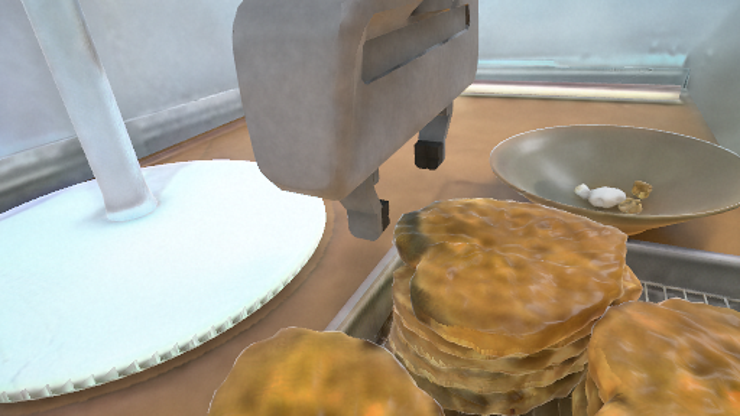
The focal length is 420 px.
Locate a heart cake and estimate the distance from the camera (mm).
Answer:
[490,269], 212 mm

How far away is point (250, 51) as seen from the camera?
0.145m

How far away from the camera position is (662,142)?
1.461ft

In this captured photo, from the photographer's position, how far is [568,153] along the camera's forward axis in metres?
0.478

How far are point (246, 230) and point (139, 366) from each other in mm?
148

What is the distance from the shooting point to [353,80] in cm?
14.0

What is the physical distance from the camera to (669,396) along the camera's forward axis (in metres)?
0.137

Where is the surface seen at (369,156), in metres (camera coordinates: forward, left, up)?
(0.169, 0.000, 0.021)

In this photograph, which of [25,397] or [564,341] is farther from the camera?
[25,397]

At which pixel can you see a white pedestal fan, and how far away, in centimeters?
[120,308], 30.8 centimeters

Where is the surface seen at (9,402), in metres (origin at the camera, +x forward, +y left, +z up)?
(0.271, 0.234, -0.126)

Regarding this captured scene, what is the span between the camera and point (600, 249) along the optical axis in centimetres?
22.1

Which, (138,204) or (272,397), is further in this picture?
(138,204)

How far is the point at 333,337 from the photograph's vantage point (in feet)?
0.535

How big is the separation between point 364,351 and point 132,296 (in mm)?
244

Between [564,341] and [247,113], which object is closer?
[247,113]

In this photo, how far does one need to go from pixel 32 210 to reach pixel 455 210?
482 mm

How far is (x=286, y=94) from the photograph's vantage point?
14.3 centimetres

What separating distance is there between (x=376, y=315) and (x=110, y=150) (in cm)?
28.7
